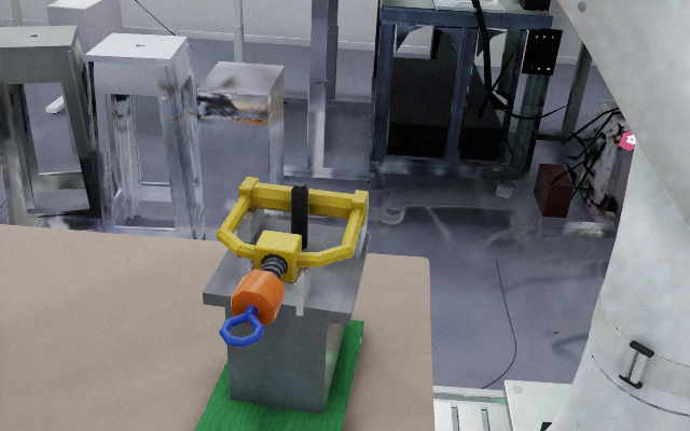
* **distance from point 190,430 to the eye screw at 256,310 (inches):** 5.9
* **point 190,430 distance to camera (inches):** 18.1
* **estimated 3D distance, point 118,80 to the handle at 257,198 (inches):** 59.6
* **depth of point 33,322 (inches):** 21.7
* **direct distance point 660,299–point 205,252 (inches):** 16.7
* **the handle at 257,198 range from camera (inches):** 18.6
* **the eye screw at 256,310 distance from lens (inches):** 14.4
